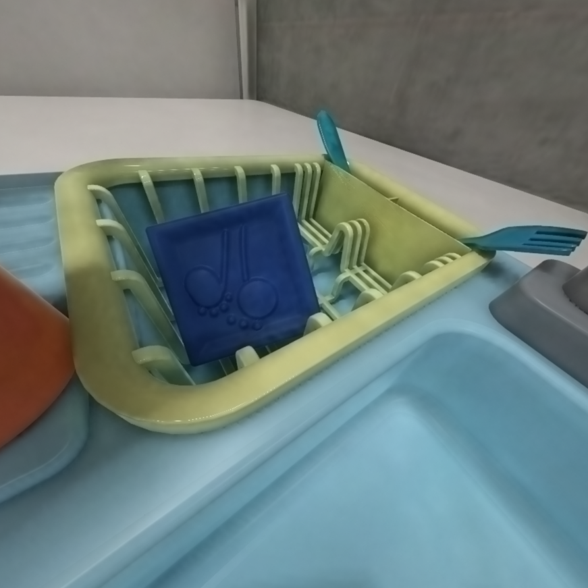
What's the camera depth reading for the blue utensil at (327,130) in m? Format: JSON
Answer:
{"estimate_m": 0.173}
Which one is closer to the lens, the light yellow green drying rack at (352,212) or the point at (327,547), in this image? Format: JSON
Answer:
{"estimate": "point at (327,547)"}
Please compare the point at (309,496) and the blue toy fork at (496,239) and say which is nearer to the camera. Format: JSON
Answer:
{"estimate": "point at (309,496)"}
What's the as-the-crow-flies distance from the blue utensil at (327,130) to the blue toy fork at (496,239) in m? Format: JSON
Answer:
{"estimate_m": 0.135}
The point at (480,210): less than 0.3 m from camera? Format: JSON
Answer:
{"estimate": false}
